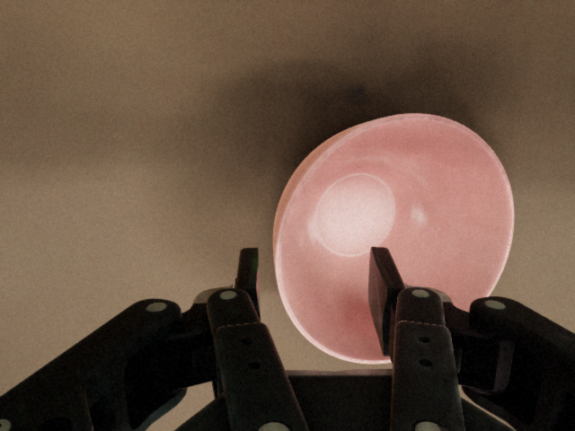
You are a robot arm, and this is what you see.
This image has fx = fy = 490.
**Question:** depth from camera for the surface at x=273, y=37
Use meters.
**Answer:** 0.233

**Question:** depth from camera for the surface at x=266, y=190
Use meters.
**Answer:** 0.255

**Question:** depth from camera for the surface at x=73, y=88
Use meters.
**Answer:** 0.215

**Question:** depth from camera for the surface at x=27, y=289
Use meters.
**Answer:** 0.234

**Question:** depth from camera for the surface at x=420, y=241
Use meters.
**Answer:** 0.277

**Question:** depth from camera for the surface at x=166, y=140
Use meters.
**Answer:** 0.233

**Question:** So how far is the surface at x=266, y=190 from the surface at x=73, y=88, in meters?
**Answer:** 0.101

